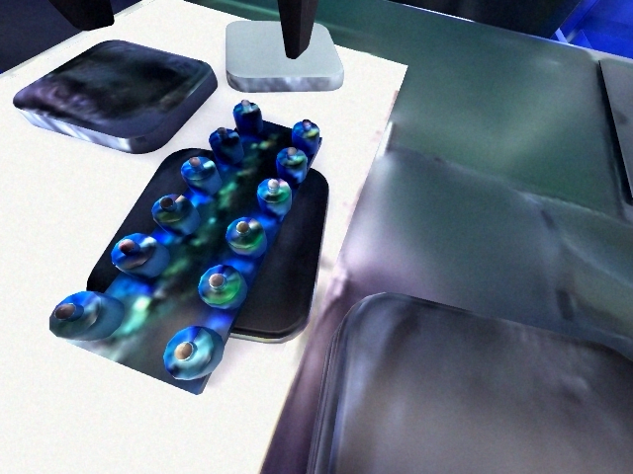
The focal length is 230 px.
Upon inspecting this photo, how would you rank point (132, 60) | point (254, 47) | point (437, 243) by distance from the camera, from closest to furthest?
1. point (437, 243)
2. point (132, 60)
3. point (254, 47)

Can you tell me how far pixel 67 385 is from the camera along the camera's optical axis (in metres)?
0.106

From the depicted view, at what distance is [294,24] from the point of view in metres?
0.060

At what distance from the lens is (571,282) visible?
16.0cm

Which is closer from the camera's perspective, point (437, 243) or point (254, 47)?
point (437, 243)

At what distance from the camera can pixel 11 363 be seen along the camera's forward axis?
0.355 ft

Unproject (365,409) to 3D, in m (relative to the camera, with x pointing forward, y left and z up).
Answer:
(0.072, -0.015, -0.054)

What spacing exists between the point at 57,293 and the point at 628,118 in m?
0.533

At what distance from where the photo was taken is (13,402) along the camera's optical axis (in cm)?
10.2

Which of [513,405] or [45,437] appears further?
[45,437]

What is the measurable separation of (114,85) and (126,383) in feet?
0.731

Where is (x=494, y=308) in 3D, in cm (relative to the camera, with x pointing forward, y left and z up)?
(14.6, -11.3, -4.6)

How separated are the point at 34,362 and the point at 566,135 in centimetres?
45.1

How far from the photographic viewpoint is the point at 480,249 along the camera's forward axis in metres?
0.166

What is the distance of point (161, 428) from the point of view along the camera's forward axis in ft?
0.335

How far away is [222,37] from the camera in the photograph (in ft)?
0.872

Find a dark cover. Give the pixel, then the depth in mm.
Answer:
(285, 293), 121 mm

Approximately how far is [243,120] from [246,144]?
0.049 feet
